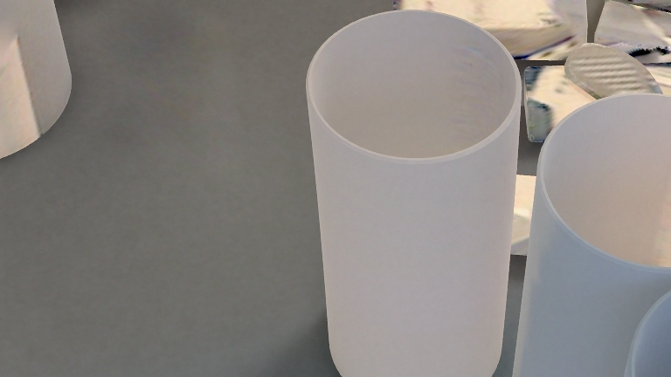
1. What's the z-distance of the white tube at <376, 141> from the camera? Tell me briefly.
Maybe 61.5 cm.
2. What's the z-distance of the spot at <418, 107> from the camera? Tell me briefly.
Maybe 60.4 cm.
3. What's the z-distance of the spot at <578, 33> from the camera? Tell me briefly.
Maybe 76.5 cm.
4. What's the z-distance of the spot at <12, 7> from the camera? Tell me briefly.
Maybe 68.7 cm.
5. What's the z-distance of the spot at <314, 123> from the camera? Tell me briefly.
Maybe 53.4 cm.
